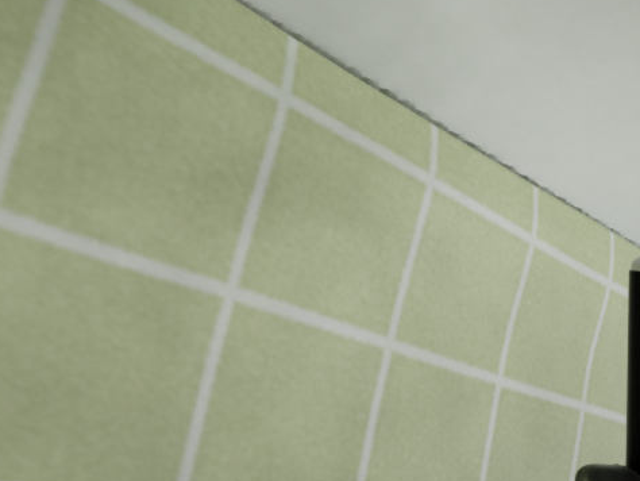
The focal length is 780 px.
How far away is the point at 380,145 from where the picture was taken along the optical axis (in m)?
0.170

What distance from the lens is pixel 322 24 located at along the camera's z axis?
152mm

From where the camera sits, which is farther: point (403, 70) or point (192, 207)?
point (403, 70)

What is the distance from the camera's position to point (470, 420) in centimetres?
19.9

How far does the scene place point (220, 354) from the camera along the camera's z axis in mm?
144

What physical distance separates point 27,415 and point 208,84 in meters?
0.063

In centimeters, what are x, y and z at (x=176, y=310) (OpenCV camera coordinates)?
(-2.5, 1.2, 13.7)

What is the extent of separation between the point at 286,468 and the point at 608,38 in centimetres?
10.1

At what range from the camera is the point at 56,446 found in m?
0.121

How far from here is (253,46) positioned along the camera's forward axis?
147 millimetres

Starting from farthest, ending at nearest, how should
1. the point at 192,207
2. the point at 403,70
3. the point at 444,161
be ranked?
the point at 444,161 → the point at 403,70 → the point at 192,207

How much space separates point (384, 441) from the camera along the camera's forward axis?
0.578ft

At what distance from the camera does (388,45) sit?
155 millimetres

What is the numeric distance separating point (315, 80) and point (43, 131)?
59 mm

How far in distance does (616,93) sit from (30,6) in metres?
0.111

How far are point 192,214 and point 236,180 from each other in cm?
1.1

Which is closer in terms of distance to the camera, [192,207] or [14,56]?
[14,56]

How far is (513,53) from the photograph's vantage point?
14.8 cm

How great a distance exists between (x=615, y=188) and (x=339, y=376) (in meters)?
0.100

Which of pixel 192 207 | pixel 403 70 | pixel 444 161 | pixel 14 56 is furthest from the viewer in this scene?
pixel 444 161

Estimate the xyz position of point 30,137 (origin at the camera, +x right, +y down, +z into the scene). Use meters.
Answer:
(-0.044, -0.016, 0.118)

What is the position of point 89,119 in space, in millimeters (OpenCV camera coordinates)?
(-37, -19, 124)
